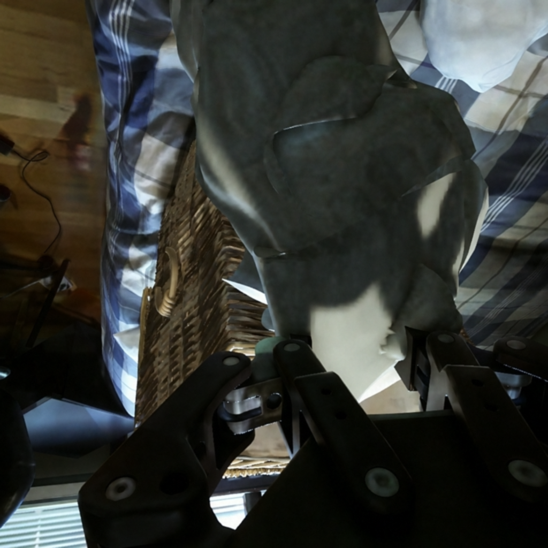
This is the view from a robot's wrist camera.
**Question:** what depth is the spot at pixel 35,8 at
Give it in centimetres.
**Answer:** 109.3

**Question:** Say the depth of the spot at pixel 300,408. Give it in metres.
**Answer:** 0.098

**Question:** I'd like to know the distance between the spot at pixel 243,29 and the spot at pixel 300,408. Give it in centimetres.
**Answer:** 12.9

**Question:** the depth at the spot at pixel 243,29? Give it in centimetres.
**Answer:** 14.5

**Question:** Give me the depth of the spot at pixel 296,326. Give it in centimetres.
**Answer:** 13.7

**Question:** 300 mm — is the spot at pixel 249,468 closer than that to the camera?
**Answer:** No

